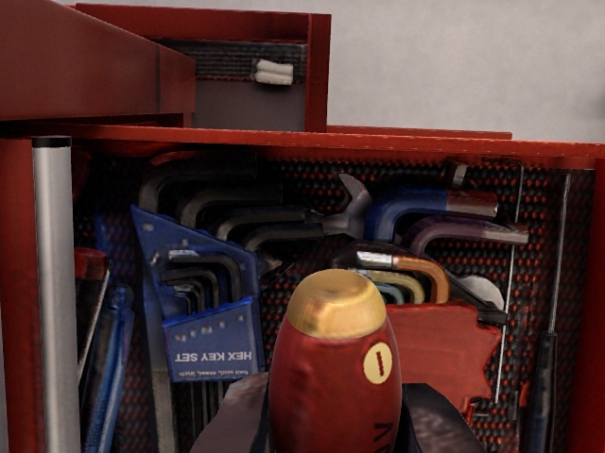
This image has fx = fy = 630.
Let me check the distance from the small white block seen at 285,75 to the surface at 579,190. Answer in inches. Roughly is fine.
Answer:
The distance is about 7 in.
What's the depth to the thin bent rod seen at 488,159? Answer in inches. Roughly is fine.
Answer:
Estimated at 9 in.
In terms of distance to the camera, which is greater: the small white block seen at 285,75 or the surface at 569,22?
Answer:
It's the surface at 569,22.
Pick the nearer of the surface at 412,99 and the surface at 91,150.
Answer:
The closer one is the surface at 91,150.
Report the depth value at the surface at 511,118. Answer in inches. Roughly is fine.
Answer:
40 in from the camera.
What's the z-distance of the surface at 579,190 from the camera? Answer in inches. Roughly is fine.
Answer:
9 in, roughly.
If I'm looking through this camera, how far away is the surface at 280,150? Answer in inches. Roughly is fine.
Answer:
Approximately 9 in.
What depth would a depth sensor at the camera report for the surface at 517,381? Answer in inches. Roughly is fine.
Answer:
It's about 10 in away.
